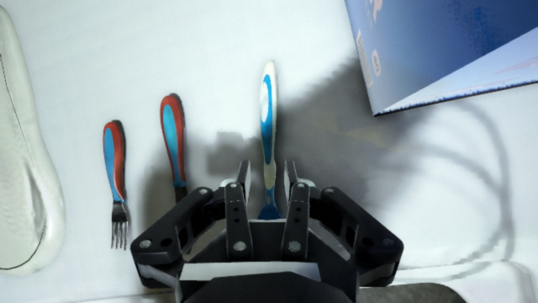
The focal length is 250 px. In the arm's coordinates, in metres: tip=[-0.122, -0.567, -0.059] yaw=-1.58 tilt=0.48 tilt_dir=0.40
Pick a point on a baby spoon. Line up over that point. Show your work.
Baby spoon: at (266, 127)
Going straight down, the gripper lands at: (269, 169)
Gap right in the image ≈ -0.002 m
Gap up in the image ≈ 0.037 m
Image right, in the arm's axes = (cos(yaw), sin(yaw)) = (cos(-1.58), sin(-1.58)) = (-0.009, -1.000)
Image up, in the arm's axes = (-sin(yaw), cos(yaw)) = (1.000, -0.009)
Move = gap right · image right + gap up · image up = -0.002 · (-0.009, -1.000) + 0.037 · (1.000, -0.009) = (0.037, 0.002) m
Goal = tip + move = (-0.122, -0.567) + (0.037, 0.002) = (-0.085, -0.565) m
Length of the move = √(0.037² + 0.002²) = 0.037 m
Lined up already (within 0.02 m)? 0.037 ≥ 0.02, so no
